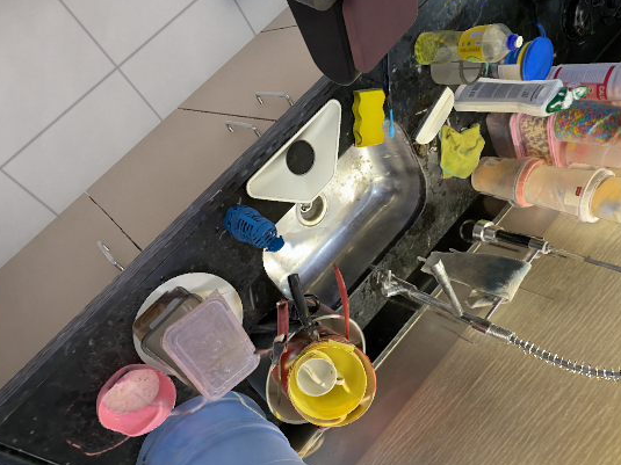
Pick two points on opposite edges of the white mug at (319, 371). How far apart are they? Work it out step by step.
Real span ≈ 8.8 cm
Opposite edges: (298, 387), (332, 363)
Span in the image = sqrt((332 - 298)^2 + (387 - 363)^2) = 42 px
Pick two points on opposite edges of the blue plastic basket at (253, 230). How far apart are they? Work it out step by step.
Real span ≈ 4.9 cm
Opposite edges: (248, 242), (261, 217)
Span in the image = sqrt((261 - 248)^2 + (242 - 217)^2) = 28 px
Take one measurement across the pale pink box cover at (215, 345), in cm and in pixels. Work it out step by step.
Real span ≈ 12.8 cm
Opposite edges: (182, 372), (241, 325)
Span in the image = sqrt((241 - 182)^2 + (372 - 325)^2) = 75 px
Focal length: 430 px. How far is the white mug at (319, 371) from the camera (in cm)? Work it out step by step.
Depth = focal length * real span / span in the image = 430 * 8.8 / 42 = 90.1 cm
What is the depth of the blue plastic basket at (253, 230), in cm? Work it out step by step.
Depth = focal length * real span / span in the image = 430 * 4.9 / 28 = 75.2 cm
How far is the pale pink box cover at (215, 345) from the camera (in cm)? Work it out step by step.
Depth = focal length * real span / span in the image = 430 * 12.8 / 75 = 73.4 cm
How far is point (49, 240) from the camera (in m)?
1.232
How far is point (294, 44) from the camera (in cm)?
122.2
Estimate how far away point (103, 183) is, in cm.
131.0
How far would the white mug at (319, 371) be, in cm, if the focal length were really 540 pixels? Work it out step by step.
Depth = focal length * real span / span in the image = 540 * 8.8 / 42 = 113.1 cm
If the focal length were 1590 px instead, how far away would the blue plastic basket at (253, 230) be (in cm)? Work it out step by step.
Depth = focal length * real span / span in the image = 1590 * 4.9 / 28 = 278.3 cm
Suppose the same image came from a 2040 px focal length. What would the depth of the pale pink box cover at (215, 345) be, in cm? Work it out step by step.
Depth = focal length * real span / span in the image = 2040 * 12.8 / 75 = 348.2 cm
